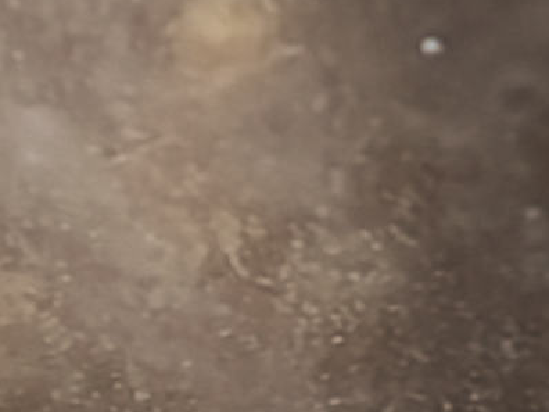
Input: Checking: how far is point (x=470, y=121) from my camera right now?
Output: About 18.9 centimeters from the camera.
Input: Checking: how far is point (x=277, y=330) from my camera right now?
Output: About 22.8 centimeters from the camera.
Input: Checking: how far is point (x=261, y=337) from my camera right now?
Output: About 23.0 centimeters from the camera.
